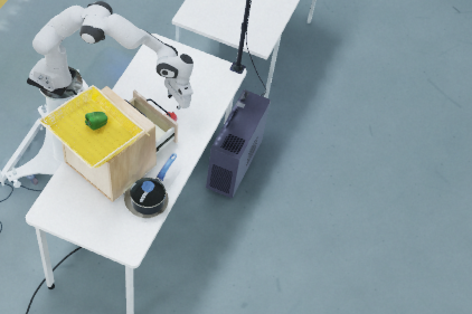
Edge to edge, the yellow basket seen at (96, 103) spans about 1.2 feet.
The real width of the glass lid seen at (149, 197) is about 0.6 feet.
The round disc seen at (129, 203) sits 12.9 feet from the camera.
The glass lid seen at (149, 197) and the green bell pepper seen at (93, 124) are 1.4 feet apart.
